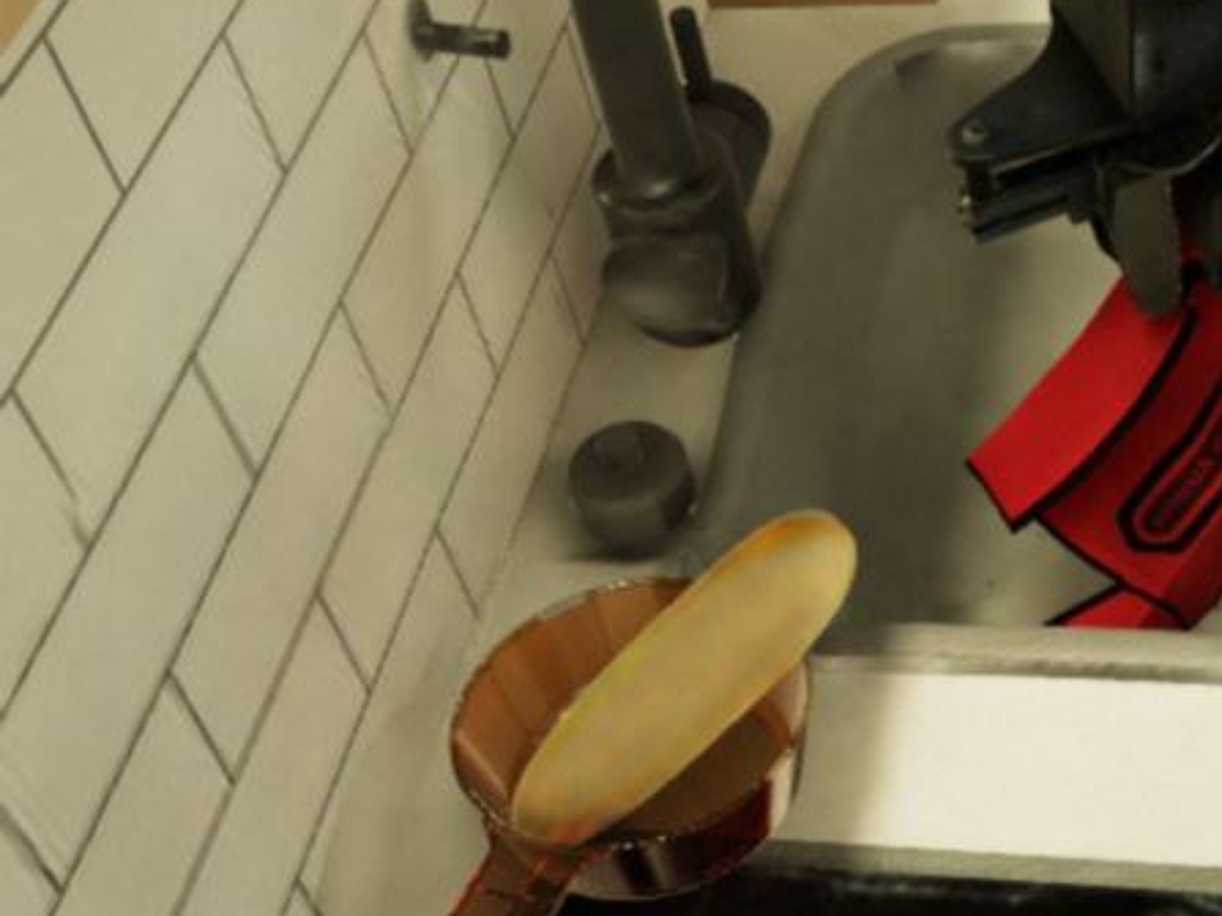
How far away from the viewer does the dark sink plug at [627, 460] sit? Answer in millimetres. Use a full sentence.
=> In camera coordinates, the dark sink plug at [627, 460] has a depth of 606 millimetres.
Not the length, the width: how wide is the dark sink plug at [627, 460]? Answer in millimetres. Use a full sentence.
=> For the dark sink plug at [627, 460], the width is 31 millimetres.
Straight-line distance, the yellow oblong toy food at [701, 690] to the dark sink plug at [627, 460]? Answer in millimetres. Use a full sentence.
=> Going straight from the yellow oblong toy food at [701, 690] to the dark sink plug at [627, 460] covers 98 millimetres.
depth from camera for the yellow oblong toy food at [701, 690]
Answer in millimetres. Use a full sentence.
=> From the lens, the yellow oblong toy food at [701, 690] is about 524 millimetres away.
